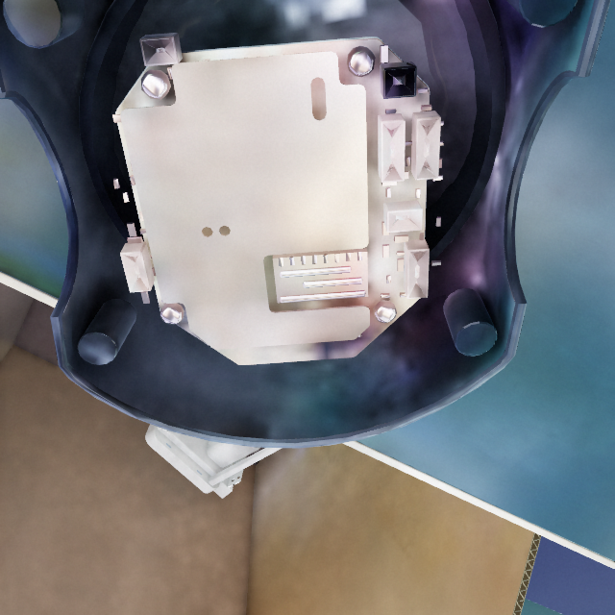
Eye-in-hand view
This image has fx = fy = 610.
Farther one, pixel 132,475 or pixel 179,380?
A. pixel 179,380
B. pixel 132,475
Answer: B. pixel 132,475
Farther one, pixel 560,336 or pixel 126,229?
A. pixel 560,336
B. pixel 126,229
Answer: A. pixel 560,336
Farther one, pixel 573,361 or pixel 126,332?
A. pixel 126,332
B. pixel 573,361
Answer: B. pixel 573,361
How far is pixel 77,563 from where the picture was taken?
A. 161 centimetres
B. 108 centimetres
C. 239 centimetres
D. 73 centimetres
Answer: D. 73 centimetres
Estimate the real-world distance between pixel 77,563 and pixel 179,380.
A. 38 centimetres
B. 254 centimetres
C. 72 centimetres
D. 135 centimetres
Answer: C. 72 centimetres
